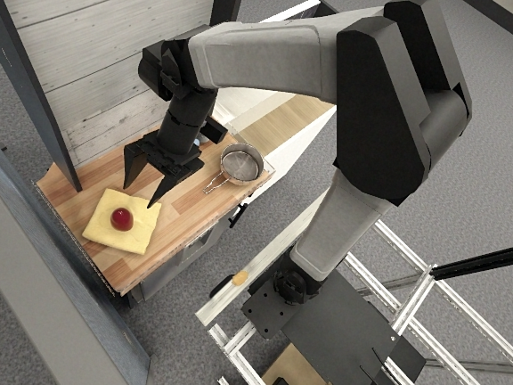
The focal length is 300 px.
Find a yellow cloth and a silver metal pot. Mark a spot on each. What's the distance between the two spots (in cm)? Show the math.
Yellow cloth: at (104, 234), depth ≈ 54.0 cm
Silver metal pot: at (238, 155), depth ≈ 68.0 cm
Offset across the image ≈ 30.0 cm
Depth offset = 68.0 - 54.0 = 14.0 cm
Distance = √(offset across the image² + depth offset²) = √(30.0² + 14.0²) = 33.1 cm
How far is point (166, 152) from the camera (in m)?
0.455
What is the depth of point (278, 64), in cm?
25.9
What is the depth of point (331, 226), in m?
0.330
